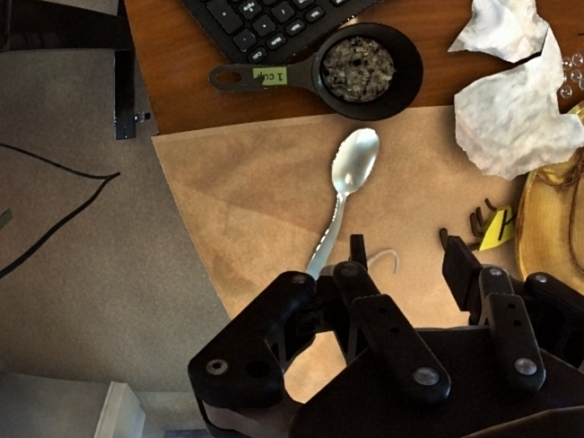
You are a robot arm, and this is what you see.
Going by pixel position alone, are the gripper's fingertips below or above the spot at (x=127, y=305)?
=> Above.
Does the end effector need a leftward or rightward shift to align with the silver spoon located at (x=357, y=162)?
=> Left.
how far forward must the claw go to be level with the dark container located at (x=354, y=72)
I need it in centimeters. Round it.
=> Around 15 cm.
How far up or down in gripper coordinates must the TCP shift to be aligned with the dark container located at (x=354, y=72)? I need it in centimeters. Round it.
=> Up: 10 cm.
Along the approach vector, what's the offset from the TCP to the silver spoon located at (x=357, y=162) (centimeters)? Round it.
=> Around 17 cm.
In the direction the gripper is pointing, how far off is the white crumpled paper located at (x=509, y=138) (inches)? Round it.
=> Around 6 in.
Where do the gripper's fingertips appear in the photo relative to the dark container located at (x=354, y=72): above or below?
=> Below.
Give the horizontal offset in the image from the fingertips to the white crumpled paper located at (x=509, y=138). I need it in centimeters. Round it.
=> Right: 13 cm.
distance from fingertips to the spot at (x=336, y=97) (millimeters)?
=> Around 179 mm.
